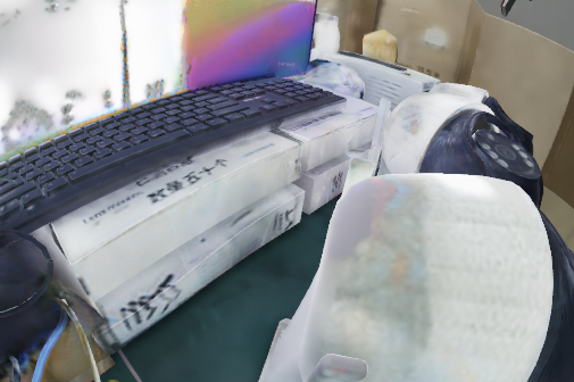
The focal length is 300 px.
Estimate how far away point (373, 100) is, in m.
0.507
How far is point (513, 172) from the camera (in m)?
0.149
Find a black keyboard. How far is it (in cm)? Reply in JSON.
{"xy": [223, 115], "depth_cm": 31.1}
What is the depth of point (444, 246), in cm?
7.3
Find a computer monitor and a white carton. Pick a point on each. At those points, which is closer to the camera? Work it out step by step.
Computer monitor: at (115, 35), depth ~ 25.7 cm
White carton: at (113, 221), depth ~ 20.0 cm
Compare the depths: 20.0 < 25.7
Answer: white carton
